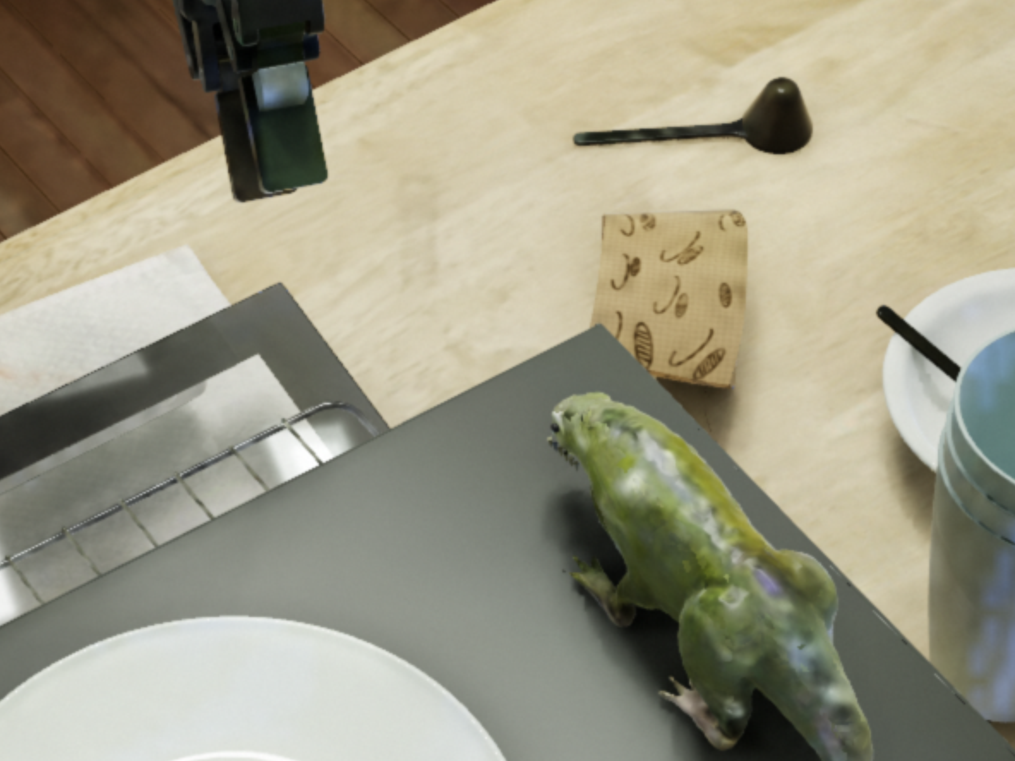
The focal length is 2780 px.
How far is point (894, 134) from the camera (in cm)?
129.7
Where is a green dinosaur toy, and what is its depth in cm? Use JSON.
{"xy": [717, 590], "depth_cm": 79.6}
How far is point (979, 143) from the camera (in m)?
1.29
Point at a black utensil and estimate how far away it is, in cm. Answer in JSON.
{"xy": [791, 122], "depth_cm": 127.8}
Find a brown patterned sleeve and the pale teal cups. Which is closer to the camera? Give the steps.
Brown patterned sleeve: pixel (664, 316), depth ≈ 116.2 cm
Pale teal cups: pixel (996, 588), depth ≈ 99.6 cm
Compare the depths: 99.6 < 116.2
Closer: pale teal cups
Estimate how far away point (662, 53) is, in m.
1.33
